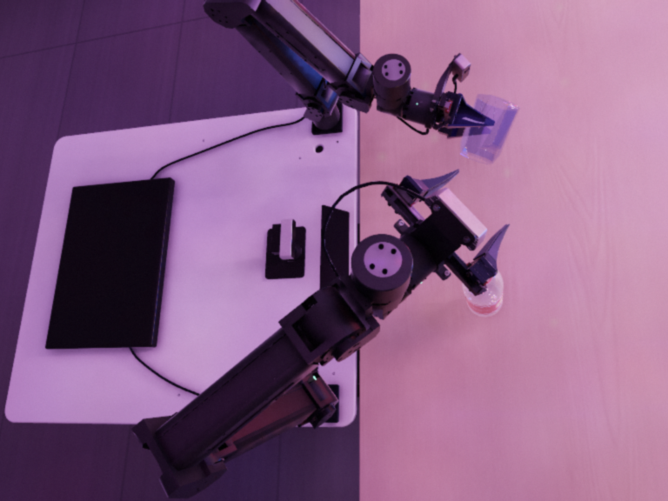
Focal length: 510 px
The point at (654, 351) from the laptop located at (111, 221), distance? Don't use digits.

forty-four inches

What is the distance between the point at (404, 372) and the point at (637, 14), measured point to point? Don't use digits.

thirty-three inches

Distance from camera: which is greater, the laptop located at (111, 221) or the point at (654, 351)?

the laptop located at (111, 221)

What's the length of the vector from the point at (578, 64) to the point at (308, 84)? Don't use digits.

twenty-one inches

